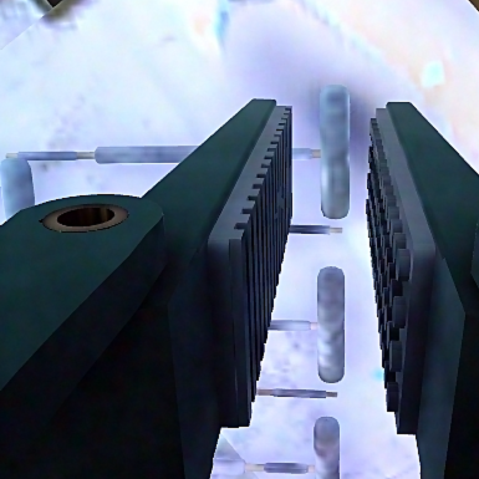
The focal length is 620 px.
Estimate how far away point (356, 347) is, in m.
0.160
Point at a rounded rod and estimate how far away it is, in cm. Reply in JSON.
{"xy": [332, 125], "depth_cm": 13.7}
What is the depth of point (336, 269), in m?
0.149
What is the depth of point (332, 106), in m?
0.136
